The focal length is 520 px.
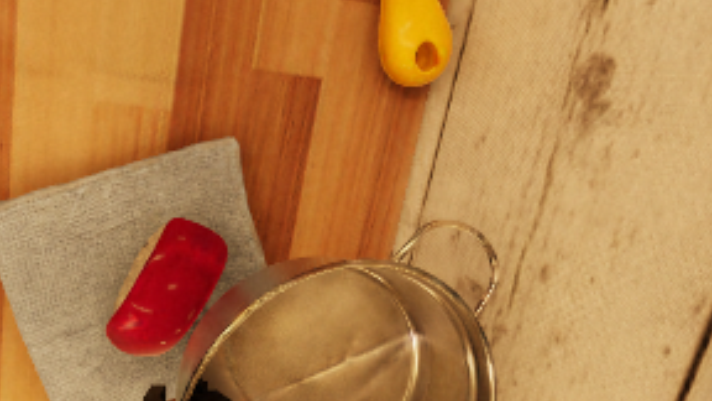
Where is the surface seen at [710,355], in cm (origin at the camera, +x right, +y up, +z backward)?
(7.3, -3.6, -14.6)

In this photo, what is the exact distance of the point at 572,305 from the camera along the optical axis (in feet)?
0.575

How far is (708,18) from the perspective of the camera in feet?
0.511

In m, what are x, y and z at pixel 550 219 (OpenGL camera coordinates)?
(0.053, -0.007, -0.185)

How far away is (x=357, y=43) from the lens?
221mm

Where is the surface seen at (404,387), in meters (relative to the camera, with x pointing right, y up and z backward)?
(0.013, -0.066, -0.193)

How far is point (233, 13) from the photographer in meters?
0.194

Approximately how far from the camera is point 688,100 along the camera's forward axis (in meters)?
0.157

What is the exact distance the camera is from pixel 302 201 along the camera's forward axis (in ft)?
0.738

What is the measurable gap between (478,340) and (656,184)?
2.28 inches

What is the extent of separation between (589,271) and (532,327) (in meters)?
0.026

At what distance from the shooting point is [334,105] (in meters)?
0.222

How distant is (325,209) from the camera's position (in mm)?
231

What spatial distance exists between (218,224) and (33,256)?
72mm

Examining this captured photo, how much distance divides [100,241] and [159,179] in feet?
0.107

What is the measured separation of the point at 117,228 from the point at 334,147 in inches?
3.81

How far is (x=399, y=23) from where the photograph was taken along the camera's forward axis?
0.699ft

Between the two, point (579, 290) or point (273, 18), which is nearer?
point (579, 290)

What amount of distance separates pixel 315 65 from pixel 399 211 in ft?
0.250
